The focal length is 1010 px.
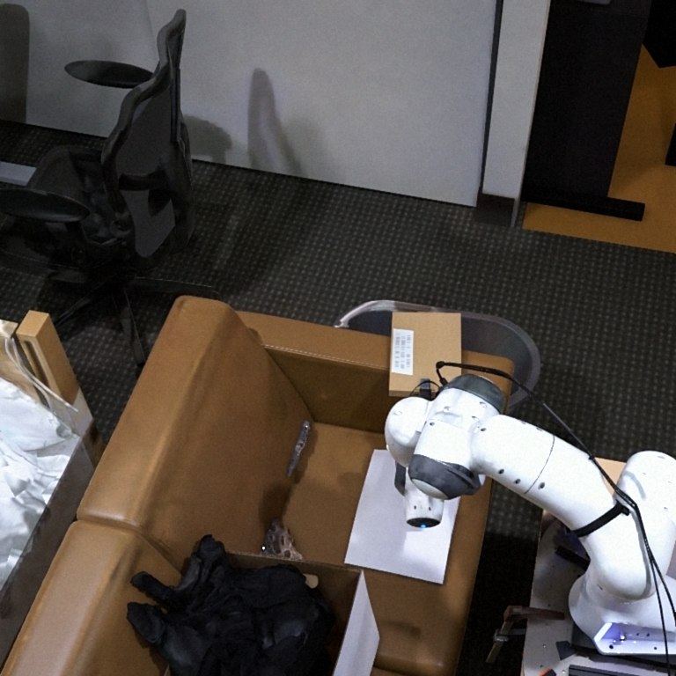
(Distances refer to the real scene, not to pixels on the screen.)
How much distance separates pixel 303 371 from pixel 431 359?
324 millimetres

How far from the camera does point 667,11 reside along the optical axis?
3.335 m

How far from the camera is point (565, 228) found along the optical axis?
11.875 ft

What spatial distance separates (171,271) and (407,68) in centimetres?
107.0

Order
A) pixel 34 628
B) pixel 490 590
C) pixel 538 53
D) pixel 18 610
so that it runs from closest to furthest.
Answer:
pixel 34 628, pixel 18 610, pixel 490 590, pixel 538 53

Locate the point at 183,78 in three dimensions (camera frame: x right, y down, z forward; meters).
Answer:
(-0.540, -0.905, 3.545)

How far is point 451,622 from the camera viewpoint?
2.230 meters

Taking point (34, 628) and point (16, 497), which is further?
point (16, 497)

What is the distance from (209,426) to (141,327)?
4.260ft

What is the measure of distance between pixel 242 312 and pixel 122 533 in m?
0.715

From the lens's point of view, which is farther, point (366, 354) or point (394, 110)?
point (394, 110)

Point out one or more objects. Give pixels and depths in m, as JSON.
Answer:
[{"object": "sofa", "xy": [216, 442], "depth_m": 2.199}, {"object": "black cloth", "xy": [231, 631], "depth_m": 1.934}, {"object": "office chair", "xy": [100, 202], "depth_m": 3.130}]

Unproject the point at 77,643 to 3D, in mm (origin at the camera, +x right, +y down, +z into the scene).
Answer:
(-471, 552, 1832)

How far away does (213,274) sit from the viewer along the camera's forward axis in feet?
11.635

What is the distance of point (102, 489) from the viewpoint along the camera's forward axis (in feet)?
6.650

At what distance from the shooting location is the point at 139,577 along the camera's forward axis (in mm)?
1932

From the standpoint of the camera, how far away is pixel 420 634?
221.4 centimetres

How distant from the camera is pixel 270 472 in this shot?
237.4 cm
